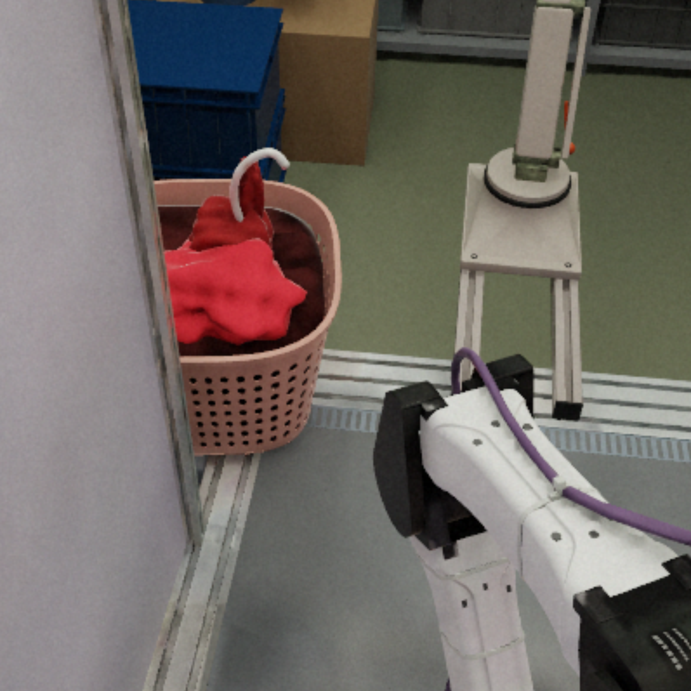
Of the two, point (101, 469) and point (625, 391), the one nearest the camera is point (101, 469).
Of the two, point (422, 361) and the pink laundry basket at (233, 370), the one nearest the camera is the pink laundry basket at (233, 370).
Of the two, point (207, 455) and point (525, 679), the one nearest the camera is point (525, 679).
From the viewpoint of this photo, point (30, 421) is 620 mm away.
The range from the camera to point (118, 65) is 656 mm.
